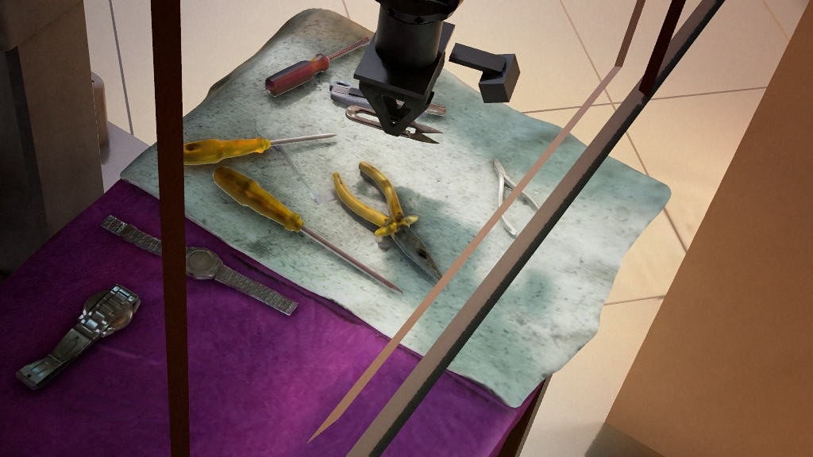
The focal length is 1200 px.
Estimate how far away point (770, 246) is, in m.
1.517
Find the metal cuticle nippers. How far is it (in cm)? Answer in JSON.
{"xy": [499, 200], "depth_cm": 118.8}
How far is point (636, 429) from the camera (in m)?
1.904
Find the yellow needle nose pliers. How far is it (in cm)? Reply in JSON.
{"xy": [391, 227], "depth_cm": 113.9}
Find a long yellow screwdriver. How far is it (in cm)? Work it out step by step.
Position in the image: (225, 182)
Edge pixels: (214, 170), (401, 295)
Span in pixels = sqrt((401 - 214)**2 + (295 - 170)**2) = 225 px
True span ~ 21.6 cm
Distance = focal length * true span / span in pixels = 1200 * 21.6 / 225 = 115.2 cm
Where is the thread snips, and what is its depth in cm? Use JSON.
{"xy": [356, 110], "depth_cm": 116.6}
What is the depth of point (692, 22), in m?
0.713
